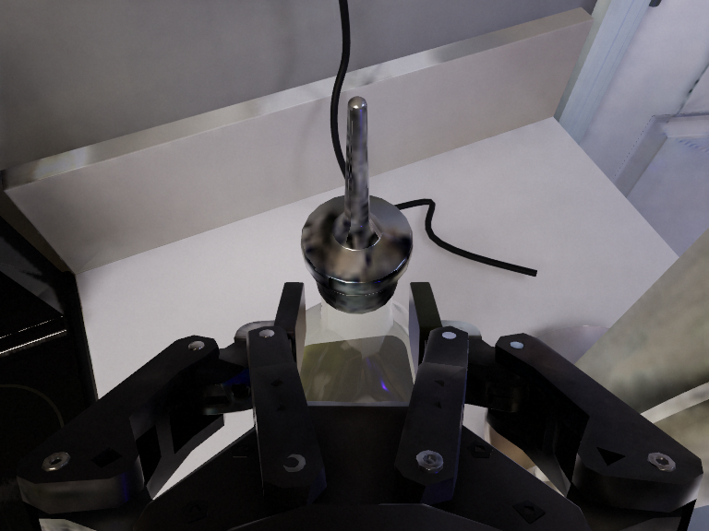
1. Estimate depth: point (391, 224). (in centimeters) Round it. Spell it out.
Fifteen centimetres
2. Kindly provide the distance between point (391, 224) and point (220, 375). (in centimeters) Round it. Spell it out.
Six centimetres
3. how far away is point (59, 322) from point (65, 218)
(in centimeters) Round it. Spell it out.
Eight centimetres
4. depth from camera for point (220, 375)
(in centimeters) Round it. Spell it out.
Fourteen centimetres
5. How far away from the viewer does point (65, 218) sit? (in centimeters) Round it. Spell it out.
Forty centimetres
